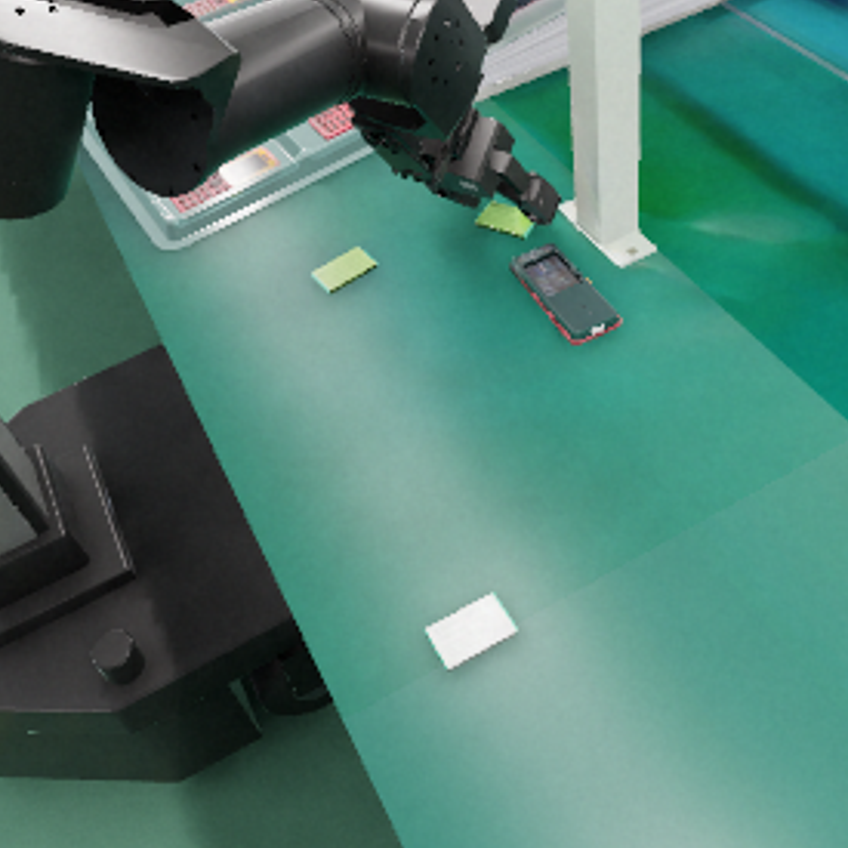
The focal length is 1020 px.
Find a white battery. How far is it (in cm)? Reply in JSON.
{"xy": [470, 642], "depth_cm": 70.5}
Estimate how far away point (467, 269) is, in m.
0.964
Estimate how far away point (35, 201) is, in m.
0.522
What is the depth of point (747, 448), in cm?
78.1
